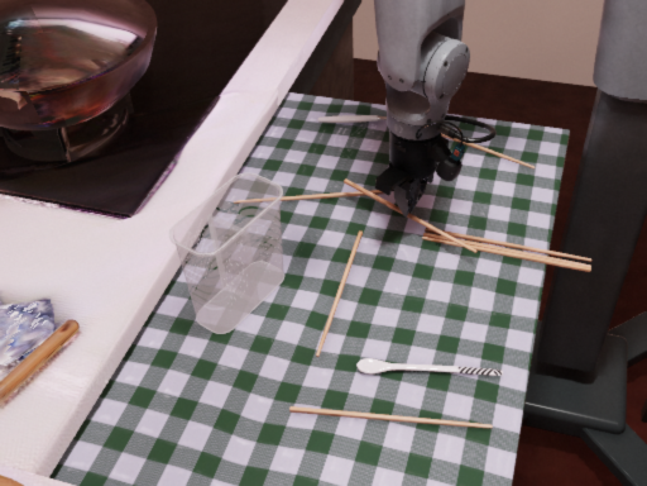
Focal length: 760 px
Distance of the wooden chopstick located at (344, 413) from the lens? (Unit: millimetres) 918mm
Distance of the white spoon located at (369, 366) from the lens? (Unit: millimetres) 969mm
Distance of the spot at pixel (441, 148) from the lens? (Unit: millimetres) 1017mm
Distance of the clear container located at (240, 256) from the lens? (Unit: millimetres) 998mm
